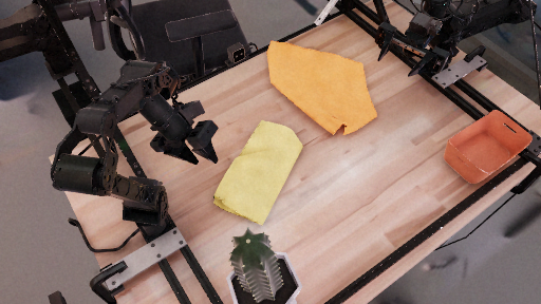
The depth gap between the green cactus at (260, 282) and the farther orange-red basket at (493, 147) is 16.7 in.
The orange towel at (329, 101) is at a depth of 46.9 in.
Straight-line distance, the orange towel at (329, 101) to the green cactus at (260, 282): 25.5 in.
